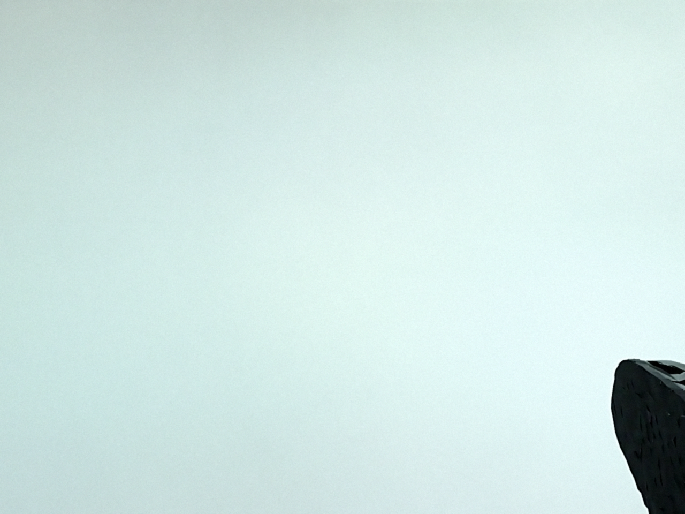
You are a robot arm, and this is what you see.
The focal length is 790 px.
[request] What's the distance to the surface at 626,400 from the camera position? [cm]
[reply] 10.2 centimeters
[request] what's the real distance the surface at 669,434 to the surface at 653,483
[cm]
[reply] 0.8 centimeters
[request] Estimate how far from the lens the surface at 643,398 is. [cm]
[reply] 9.7 centimeters
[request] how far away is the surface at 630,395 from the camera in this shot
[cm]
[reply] 10.1 centimeters
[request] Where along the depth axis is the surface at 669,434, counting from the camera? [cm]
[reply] 9.0 centimeters
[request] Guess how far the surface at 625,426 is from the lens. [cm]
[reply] 10.3 centimeters
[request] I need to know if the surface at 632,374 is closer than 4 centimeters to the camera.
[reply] No
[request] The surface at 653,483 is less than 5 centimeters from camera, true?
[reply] No
